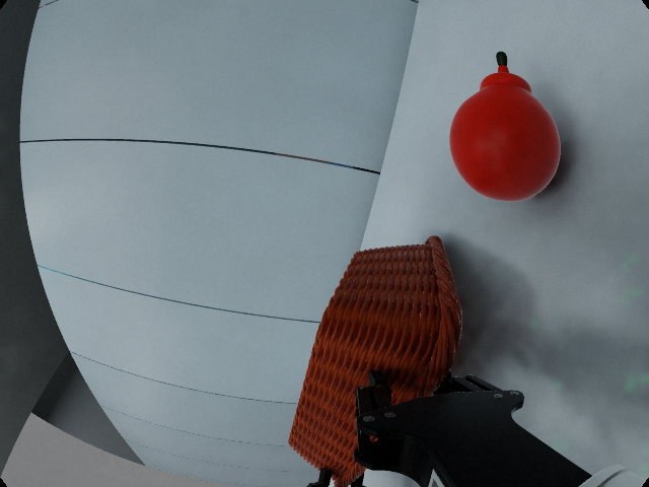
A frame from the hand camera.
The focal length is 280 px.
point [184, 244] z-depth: 58.7 centimeters.
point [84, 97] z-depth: 40.7 centimeters.
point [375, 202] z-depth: 56.3 centimeters.
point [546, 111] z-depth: 11.9 centimeters.
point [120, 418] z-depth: 92.2 centimeters.
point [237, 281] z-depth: 64.0 centimeters.
